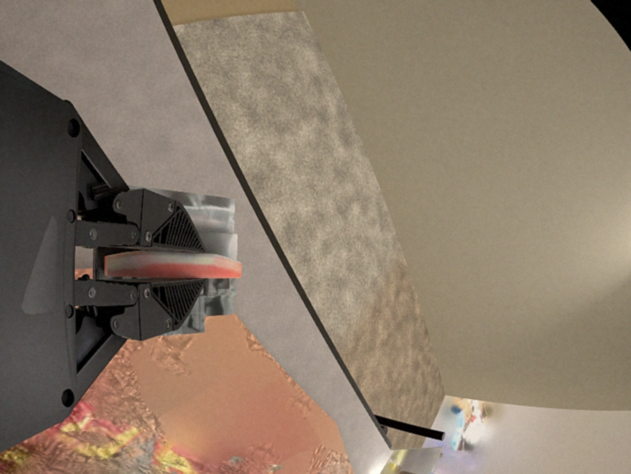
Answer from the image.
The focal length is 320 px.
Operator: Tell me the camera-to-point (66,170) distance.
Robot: ~0.063 meters
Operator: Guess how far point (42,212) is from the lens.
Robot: ~0.056 meters
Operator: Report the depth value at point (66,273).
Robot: ~0.064 meters
